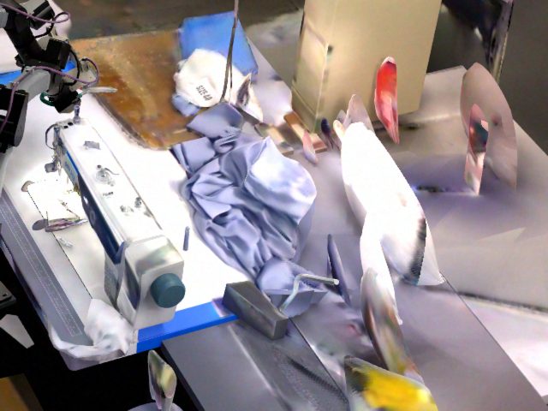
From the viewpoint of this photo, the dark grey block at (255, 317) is 4.01 m away.
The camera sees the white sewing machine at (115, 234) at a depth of 3.93 m.
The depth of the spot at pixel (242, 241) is 4.23 m.
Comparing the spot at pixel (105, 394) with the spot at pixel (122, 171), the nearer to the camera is the spot at pixel (122, 171).
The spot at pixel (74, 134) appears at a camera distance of 4.17 m.
